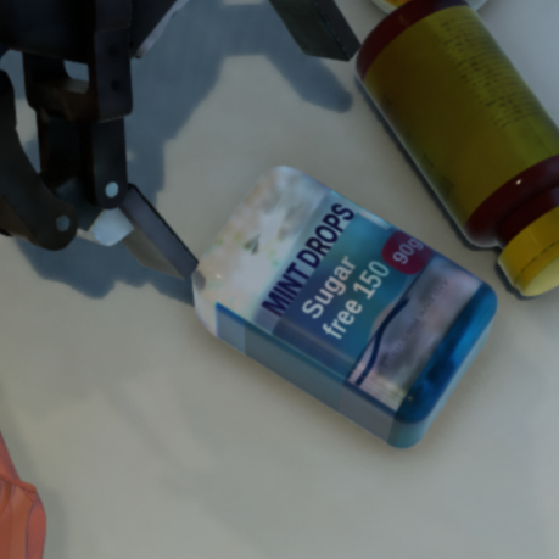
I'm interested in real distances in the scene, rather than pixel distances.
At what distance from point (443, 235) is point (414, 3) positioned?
0.084 m

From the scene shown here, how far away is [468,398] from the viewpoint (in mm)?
535

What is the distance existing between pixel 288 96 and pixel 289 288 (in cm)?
10.6

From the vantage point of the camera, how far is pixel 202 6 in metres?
0.595

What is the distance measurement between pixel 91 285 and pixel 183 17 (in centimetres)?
11.6

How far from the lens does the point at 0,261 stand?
21.76 inches

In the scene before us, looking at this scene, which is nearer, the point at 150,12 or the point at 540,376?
the point at 150,12

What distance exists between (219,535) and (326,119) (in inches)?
6.47

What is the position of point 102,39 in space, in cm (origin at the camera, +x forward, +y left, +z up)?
(40.4, 4.7, 6.3)

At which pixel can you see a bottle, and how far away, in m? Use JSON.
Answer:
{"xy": [453, 73], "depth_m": 0.529}

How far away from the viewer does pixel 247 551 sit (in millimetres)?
513

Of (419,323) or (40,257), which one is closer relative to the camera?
(419,323)

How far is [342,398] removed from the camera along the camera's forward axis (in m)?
0.508

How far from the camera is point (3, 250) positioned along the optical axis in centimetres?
55.4

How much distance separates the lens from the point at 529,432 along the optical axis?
53.0cm

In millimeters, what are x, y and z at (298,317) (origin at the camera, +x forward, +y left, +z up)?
(498, -6, -12)

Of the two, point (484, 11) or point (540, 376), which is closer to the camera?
point (540, 376)

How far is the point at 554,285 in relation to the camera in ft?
1.774
